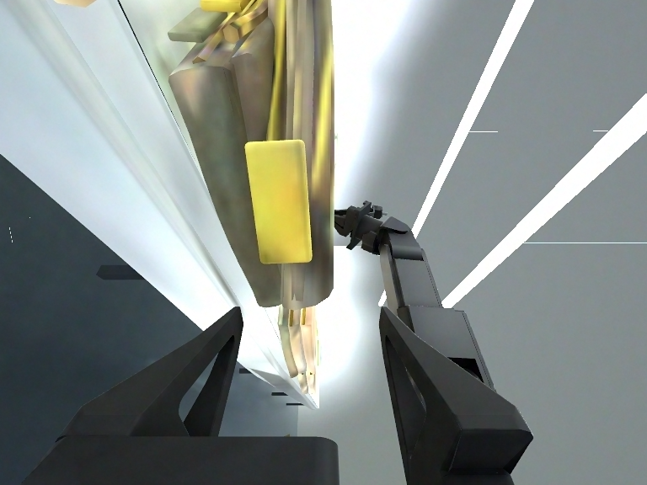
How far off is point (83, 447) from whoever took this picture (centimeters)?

6.4 cm

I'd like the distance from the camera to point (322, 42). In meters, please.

0.154 m

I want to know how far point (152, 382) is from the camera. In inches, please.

3.3 in

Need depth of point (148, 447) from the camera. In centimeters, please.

6.4 cm

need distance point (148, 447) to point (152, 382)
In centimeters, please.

2.2 cm

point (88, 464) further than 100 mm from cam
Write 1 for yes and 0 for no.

0

